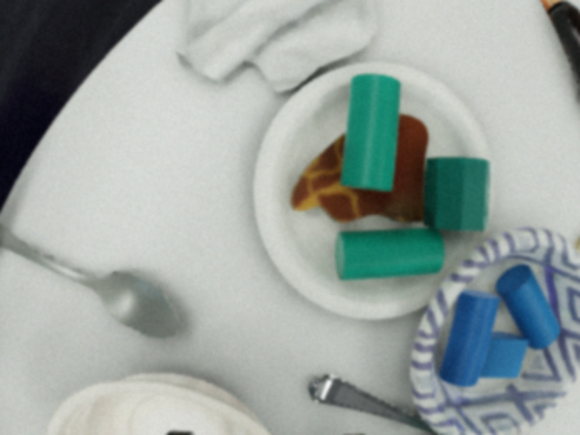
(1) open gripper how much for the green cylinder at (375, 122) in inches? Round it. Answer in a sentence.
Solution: In reality, the green cylinder at (375, 122) is 1 inch wide.
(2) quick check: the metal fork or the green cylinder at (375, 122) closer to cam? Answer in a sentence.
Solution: Looking at the metal fork and the green cylinder at (375, 122), the camera sits closer to the green cylinder.
